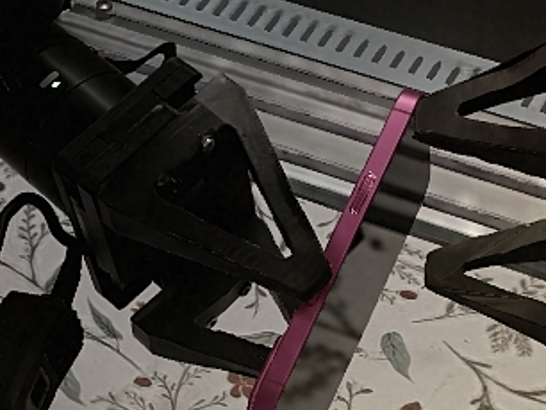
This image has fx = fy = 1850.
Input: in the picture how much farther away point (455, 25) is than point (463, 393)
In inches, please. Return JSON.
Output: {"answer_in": 7.4}
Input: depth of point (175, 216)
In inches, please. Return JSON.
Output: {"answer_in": 25.1}
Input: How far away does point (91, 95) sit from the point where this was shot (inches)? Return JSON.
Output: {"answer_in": 27.5}
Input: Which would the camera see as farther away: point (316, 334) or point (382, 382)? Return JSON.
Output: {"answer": "point (382, 382)"}
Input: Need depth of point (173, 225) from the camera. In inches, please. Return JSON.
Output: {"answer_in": 25.1}
